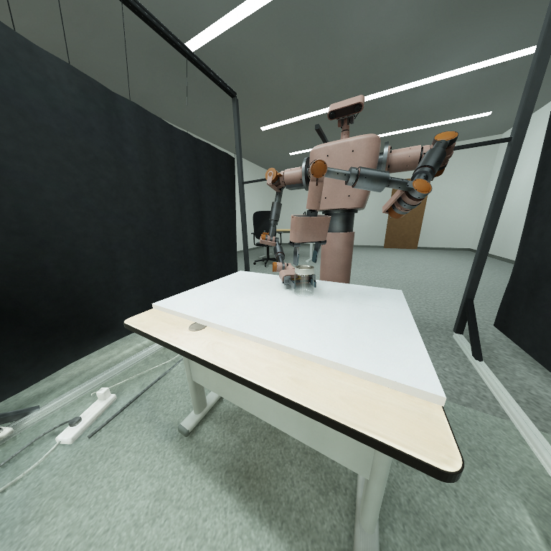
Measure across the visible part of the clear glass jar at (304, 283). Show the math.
Physical size ≈ 8.3 cm
Opposite edges: (304, 274), (304, 296)
Size in the image = 296 - 274 = 22 px
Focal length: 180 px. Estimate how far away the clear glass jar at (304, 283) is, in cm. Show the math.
Depth = focal length * physical size / size in the image = 180 * 8.3 / 22 = 67.9 cm
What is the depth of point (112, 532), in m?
0.52
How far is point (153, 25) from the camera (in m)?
1.05
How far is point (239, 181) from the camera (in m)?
1.87
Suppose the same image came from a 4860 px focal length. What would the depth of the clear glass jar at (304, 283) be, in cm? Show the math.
Depth = focal length * physical size / size in the image = 4860 * 8.3 / 22 = 1833.5 cm
